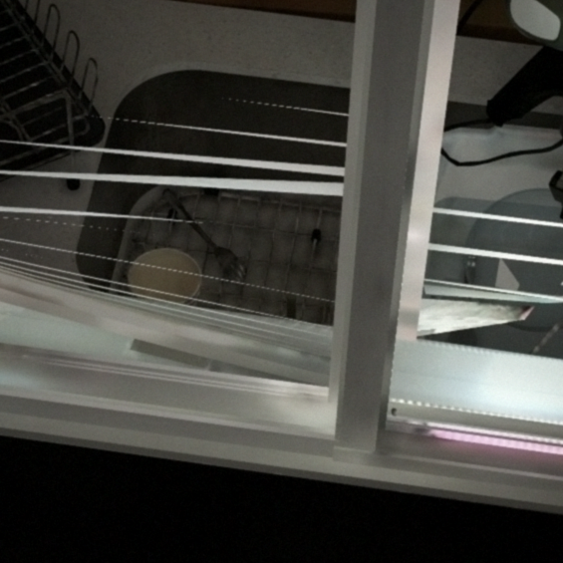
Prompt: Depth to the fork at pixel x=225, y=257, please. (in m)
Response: 2.48 metres

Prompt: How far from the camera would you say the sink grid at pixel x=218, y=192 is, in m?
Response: 2.56 metres

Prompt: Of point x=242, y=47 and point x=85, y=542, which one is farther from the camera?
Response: point x=242, y=47

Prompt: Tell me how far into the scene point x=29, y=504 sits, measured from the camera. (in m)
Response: 1.96 metres

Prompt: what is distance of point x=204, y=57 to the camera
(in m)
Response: 2.41 metres

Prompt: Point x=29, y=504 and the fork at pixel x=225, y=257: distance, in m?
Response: 0.61 metres

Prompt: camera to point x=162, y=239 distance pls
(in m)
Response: 2.54 metres

